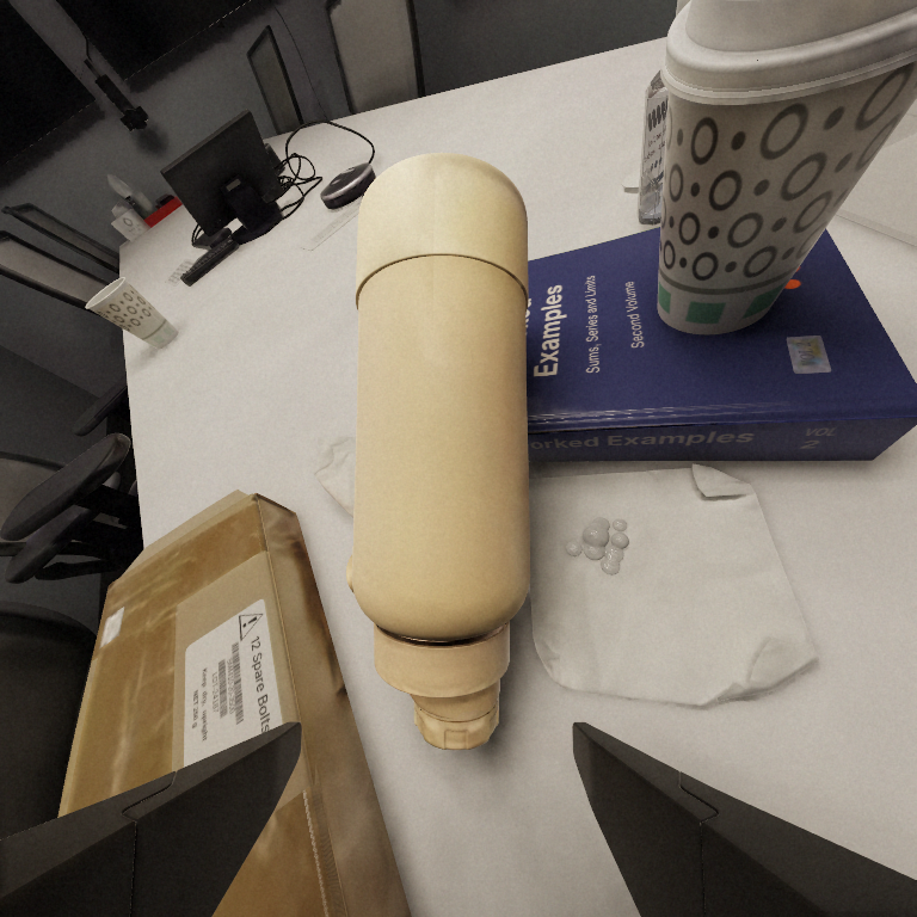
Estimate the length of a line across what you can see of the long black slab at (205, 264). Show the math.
Physical span ≈ 17.2 cm
Opposite edges: (184, 282), (235, 242)
Span in the image = sqrt((235 - 184)^2 + (282 - 242)^2) = 65 px
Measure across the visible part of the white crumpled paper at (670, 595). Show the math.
Physical span ≈ 11.8 cm
Opposite edges: (660, 470), (680, 703)
Span in the image = sqrt((680 - 660)^2 + (703 - 470)^2) = 234 px
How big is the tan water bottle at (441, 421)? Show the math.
Physical span ≈ 20.6 cm
Opposite edges: (441, 152), (441, 645)
Span in the image = 645 - 152 = 493 px
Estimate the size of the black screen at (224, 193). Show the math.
Physical span ≈ 26.0 cm
Opposite edges: (192, 217), (270, 160)
Span in the image = sqrt((270 - 192)^2 + (217 - 160)^2) = 97 px
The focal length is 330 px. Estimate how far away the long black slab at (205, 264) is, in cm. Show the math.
Depth = focal length * physical span / span in the image = 330 * 17.2 / 65 = 87.3 cm
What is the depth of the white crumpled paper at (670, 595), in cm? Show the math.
Depth = focal length * physical span / span in the image = 330 * 11.8 / 234 = 16.6 cm
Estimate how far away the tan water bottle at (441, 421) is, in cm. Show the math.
Depth = focal length * physical span / span in the image = 330 * 20.6 / 493 = 13.8 cm
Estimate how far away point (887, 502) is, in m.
0.160
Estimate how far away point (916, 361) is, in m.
0.185
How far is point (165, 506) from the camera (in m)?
0.384
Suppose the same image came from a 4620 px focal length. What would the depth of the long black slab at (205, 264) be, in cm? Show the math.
Depth = focal length * physical span / span in the image = 4620 * 17.2 / 65 = 1222.5 cm
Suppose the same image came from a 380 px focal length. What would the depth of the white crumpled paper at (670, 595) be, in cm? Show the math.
Depth = focal length * physical span / span in the image = 380 * 11.8 / 234 = 19.2 cm
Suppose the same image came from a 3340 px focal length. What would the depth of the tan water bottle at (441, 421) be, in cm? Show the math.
Depth = focal length * physical span / span in the image = 3340 * 20.6 / 493 = 139.6 cm
